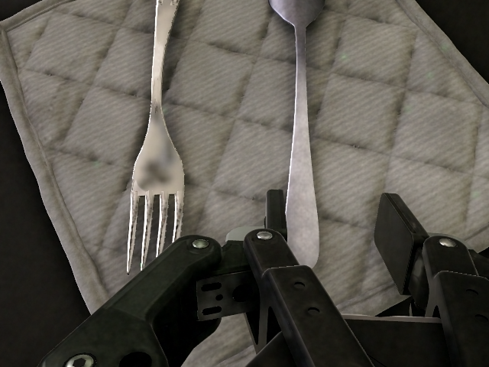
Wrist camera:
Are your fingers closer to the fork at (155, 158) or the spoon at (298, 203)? spoon
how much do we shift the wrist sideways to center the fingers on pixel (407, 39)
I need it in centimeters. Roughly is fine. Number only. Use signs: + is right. 5
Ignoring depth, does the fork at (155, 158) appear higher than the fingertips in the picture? yes
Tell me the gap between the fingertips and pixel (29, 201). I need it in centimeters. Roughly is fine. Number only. 14
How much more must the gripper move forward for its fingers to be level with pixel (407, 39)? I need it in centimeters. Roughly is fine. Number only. 7
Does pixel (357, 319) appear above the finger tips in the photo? no
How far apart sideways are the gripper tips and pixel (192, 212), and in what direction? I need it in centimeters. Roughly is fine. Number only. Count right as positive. -6
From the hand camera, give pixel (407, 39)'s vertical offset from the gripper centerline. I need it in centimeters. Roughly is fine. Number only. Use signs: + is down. -6
